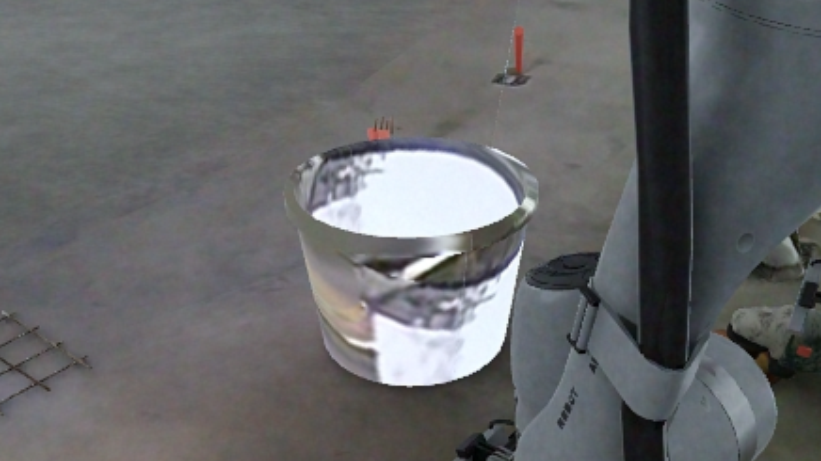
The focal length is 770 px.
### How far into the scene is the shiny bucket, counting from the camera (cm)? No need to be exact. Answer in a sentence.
I'd say 111 cm.

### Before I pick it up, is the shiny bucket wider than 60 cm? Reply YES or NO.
NO

